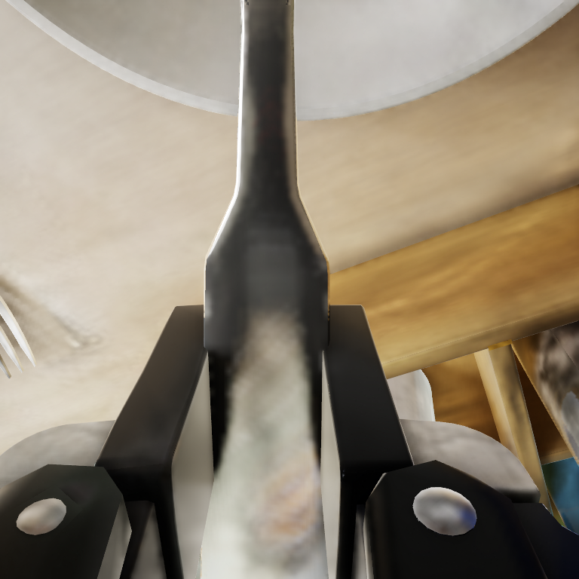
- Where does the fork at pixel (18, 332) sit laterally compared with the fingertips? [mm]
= 95 left
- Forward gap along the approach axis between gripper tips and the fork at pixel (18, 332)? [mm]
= 93
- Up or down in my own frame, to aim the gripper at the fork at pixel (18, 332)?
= down
